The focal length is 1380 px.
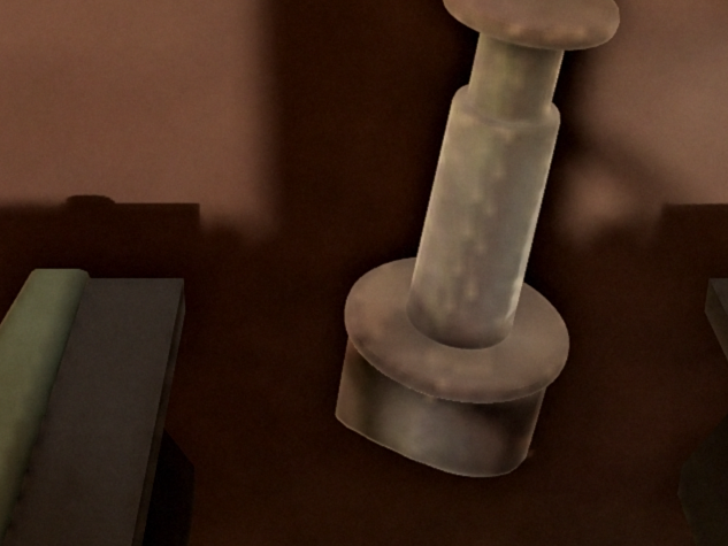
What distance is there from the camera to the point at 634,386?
140mm

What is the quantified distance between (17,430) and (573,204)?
5.8 cm

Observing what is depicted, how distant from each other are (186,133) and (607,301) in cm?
4.4

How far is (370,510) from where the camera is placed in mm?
151

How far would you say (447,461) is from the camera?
0.120m

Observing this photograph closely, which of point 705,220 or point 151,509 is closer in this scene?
point 151,509

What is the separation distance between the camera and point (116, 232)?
4.97 inches

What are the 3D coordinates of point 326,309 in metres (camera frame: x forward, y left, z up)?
(0.133, 0.004, -0.004)

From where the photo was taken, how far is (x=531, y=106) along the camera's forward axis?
0.349ft

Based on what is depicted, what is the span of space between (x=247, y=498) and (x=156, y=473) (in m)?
0.041

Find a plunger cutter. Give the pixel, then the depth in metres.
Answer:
[418,345], 0.117 metres

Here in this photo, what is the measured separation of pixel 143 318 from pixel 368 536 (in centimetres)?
6.0

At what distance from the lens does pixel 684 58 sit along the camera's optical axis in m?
0.116

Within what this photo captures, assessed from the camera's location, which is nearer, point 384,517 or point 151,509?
point 151,509

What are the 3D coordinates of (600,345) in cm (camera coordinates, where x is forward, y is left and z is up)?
(13.6, -2.3, -0.7)

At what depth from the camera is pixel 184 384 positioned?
5.46 inches

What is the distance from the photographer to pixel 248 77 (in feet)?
0.381

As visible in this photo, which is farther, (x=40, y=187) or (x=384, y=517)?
(x=384, y=517)
